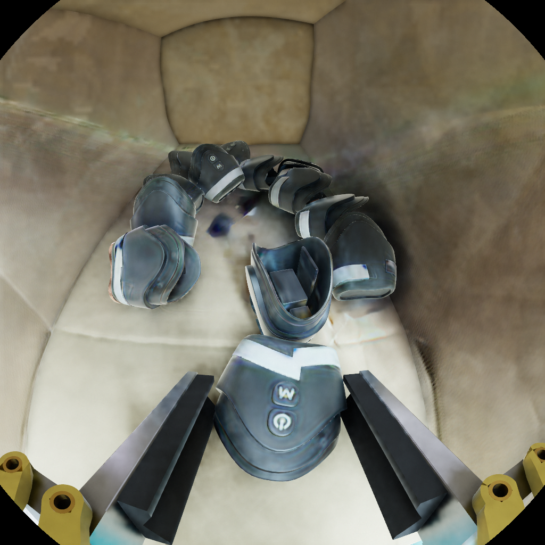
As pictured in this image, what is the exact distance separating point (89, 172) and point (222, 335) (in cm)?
20.7

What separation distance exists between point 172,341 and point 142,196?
4.25 inches

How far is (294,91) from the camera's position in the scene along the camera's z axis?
0.357 m

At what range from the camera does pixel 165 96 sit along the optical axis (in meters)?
0.336

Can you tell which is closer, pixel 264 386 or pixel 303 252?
pixel 264 386

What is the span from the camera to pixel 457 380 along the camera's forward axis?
0.285 feet

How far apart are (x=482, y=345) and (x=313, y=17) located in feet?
1.545

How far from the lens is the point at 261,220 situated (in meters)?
0.232

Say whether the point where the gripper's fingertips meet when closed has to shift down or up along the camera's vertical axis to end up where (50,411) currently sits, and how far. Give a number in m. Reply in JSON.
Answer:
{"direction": "down", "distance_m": 0.034}

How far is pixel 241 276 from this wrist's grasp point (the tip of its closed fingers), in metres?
0.100

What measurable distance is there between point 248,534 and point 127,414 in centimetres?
9.1

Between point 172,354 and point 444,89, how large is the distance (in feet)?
0.770

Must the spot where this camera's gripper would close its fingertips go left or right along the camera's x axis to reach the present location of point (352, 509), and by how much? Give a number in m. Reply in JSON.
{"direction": "right", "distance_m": 0.037}

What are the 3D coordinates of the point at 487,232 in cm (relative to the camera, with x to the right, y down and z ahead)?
(10.9, -2.0, 8.4)

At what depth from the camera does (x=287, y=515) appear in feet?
0.233

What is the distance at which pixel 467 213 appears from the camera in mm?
97

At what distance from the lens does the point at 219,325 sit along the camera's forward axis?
0.148 meters

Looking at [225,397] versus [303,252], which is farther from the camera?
[303,252]

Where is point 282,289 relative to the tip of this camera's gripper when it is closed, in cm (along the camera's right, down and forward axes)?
(0.2, -4.4, 2.5)

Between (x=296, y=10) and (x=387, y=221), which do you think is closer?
(x=387, y=221)

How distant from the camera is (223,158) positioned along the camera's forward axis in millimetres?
225

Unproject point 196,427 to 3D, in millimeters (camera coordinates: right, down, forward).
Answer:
(-28, 57, 71)

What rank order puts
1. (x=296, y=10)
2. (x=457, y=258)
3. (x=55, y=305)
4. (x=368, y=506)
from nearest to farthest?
1. (x=368, y=506)
2. (x=457, y=258)
3. (x=55, y=305)
4. (x=296, y=10)

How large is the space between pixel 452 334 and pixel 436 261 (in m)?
0.047

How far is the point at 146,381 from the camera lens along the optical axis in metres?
0.116

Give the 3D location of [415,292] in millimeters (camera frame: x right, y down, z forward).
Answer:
(96, 14, 140)

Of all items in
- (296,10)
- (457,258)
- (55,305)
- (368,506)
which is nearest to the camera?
(368,506)
